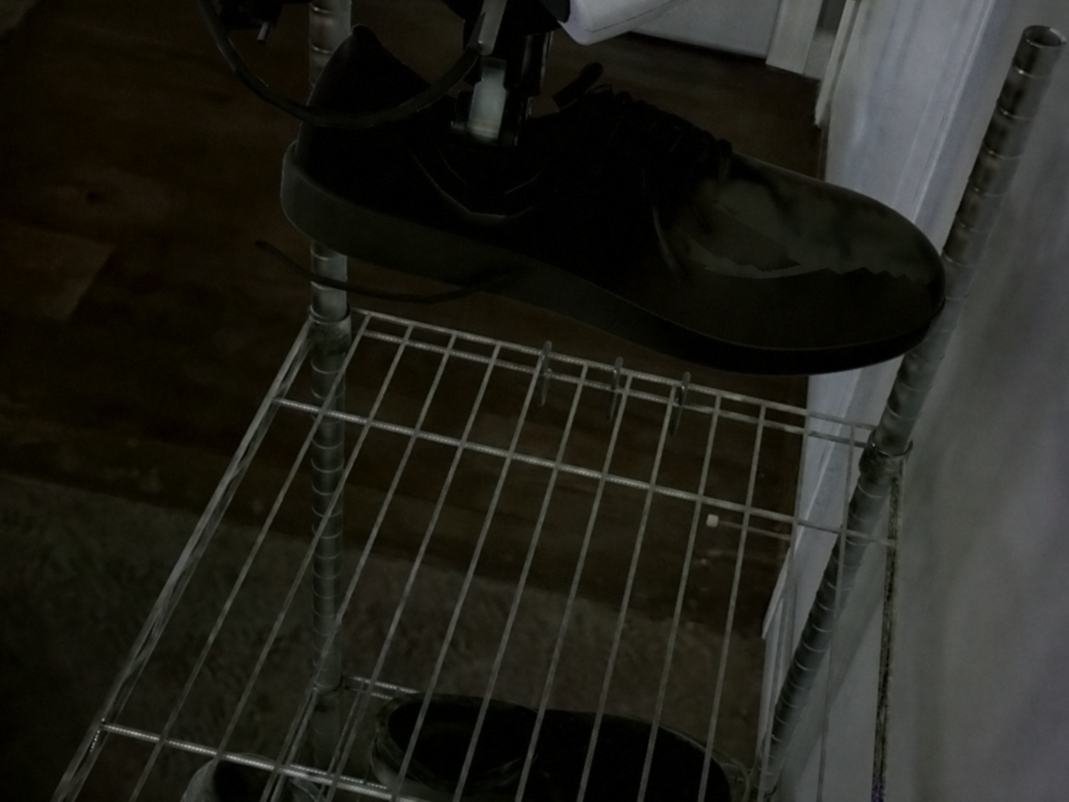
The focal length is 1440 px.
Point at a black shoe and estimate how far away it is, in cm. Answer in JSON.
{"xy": [410, 202], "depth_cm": 65.6}
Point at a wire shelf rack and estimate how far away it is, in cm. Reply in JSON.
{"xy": [971, 236], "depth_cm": 81.0}
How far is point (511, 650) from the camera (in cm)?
147.5
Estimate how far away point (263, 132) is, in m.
2.060
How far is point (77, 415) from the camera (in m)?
1.634
